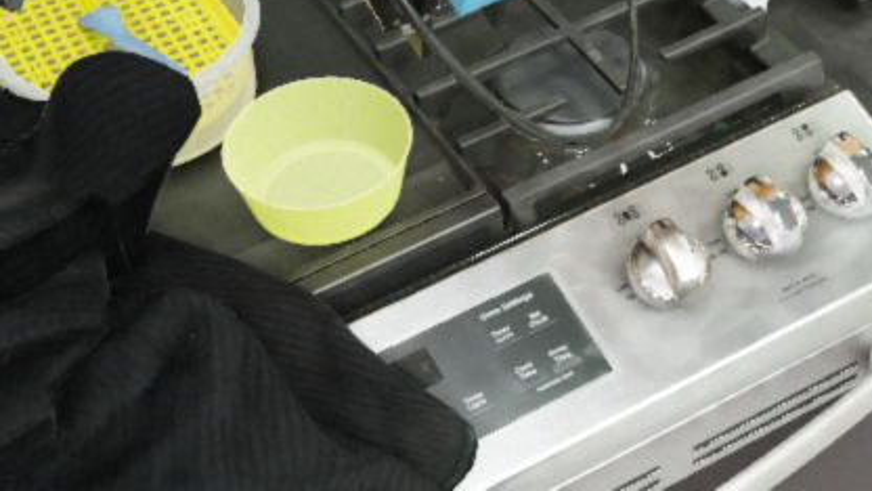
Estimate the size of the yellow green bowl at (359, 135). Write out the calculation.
Physical span ~ 11.8 cm
Opposite edges: (222, 161), (406, 161)
Span in pixels = 406 - 222 = 184 px
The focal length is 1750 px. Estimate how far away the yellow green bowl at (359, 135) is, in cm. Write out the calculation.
Distance = focal length * physical span / span in pixels = 1750 * 11.8 / 184 = 112.2 cm
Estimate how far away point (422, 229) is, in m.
1.087
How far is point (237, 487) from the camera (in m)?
0.982
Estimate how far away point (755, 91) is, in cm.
116.3
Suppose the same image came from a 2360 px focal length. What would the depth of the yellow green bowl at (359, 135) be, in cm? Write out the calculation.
Distance = focal length * physical span / span in pixels = 2360 * 11.8 / 184 = 151.3 cm
